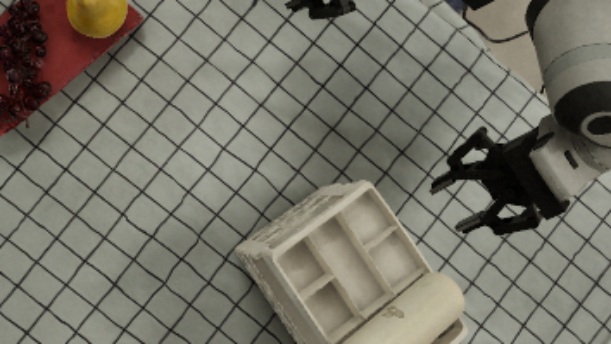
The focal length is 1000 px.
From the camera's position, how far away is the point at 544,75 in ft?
3.46

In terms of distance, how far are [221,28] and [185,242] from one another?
0.29 m

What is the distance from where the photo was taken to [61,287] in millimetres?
1284

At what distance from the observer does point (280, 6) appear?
135.8 cm

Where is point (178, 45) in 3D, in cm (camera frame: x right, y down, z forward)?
(-16.9, -16.8, 132.5)

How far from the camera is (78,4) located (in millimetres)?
1172

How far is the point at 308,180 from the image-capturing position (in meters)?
1.36

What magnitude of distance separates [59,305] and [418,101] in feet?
1.83

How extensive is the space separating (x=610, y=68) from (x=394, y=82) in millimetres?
429

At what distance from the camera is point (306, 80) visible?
1.36 metres

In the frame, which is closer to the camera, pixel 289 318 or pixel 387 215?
pixel 387 215

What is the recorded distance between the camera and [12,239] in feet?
4.18

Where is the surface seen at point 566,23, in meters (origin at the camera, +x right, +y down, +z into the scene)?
(0.271, -0.154, 1.040)

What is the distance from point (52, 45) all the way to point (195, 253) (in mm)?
326

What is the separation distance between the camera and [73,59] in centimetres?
124.9

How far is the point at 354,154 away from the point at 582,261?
36.6 centimetres

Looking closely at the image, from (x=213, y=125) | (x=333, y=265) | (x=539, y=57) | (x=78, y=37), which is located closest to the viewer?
(x=539, y=57)

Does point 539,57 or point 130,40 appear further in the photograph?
point 130,40

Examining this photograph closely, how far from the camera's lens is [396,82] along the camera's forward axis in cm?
139.1

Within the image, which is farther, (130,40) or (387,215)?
(130,40)

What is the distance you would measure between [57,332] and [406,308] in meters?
0.47

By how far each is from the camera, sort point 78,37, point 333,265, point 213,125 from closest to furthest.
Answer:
1. point 333,265
2. point 78,37
3. point 213,125

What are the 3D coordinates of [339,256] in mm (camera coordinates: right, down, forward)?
(39, 98, 1168)
